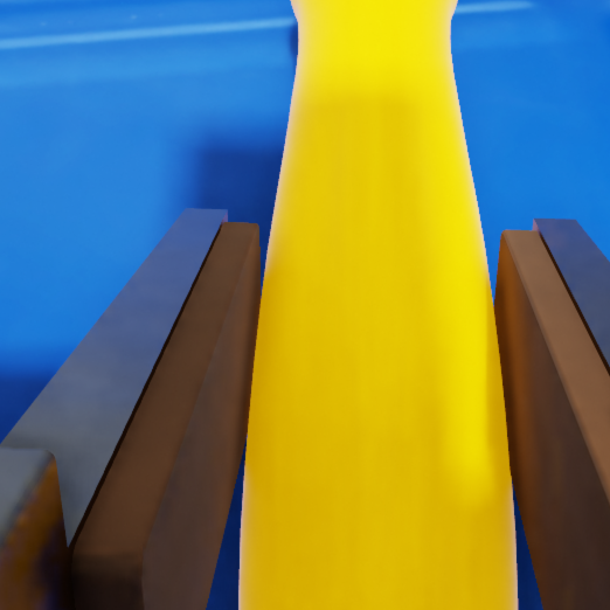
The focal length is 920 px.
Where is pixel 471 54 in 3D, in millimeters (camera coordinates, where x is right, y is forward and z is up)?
(26, 145, 40)

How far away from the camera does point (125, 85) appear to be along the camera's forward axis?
0.468ft

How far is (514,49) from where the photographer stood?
14.5 centimetres

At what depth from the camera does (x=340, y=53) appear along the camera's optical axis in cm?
9.3

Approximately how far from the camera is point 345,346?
0.233 ft

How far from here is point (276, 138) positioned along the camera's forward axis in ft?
0.444

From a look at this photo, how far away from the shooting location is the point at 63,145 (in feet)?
0.446

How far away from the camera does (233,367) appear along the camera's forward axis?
67 millimetres

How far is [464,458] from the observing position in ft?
0.222

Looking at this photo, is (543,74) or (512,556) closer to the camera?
(512,556)

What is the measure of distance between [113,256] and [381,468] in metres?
0.069

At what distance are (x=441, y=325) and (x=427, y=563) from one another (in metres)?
0.020

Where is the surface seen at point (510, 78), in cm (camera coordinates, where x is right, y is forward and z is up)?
(3.2, 14.1, 3.5)

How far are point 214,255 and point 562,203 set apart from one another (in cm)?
6.9

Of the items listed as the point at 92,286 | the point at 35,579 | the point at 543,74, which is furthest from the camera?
the point at 543,74

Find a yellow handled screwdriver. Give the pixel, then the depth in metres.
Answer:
(349, 358), 0.070 metres

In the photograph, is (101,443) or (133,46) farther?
(133,46)

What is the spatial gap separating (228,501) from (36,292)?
6.4 cm
